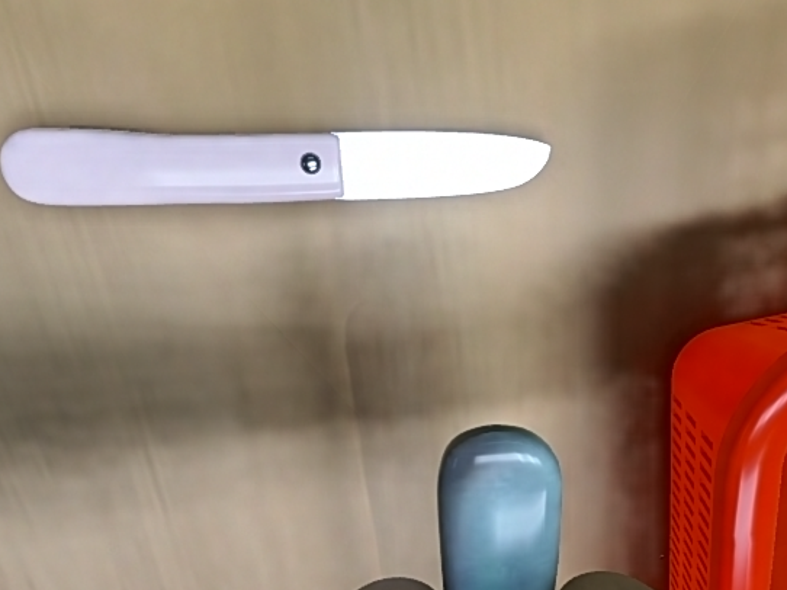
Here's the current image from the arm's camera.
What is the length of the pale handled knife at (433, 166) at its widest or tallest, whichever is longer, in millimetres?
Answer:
168 millimetres.
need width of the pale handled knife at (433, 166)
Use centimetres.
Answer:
My estimate is 2.1 centimetres.
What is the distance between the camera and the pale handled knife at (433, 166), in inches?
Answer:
Estimated at 7.9 inches.
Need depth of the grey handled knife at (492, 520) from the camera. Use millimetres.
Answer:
Somewhere near 100 millimetres.
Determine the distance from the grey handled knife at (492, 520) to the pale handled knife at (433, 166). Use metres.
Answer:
They're about 0.141 metres apart.
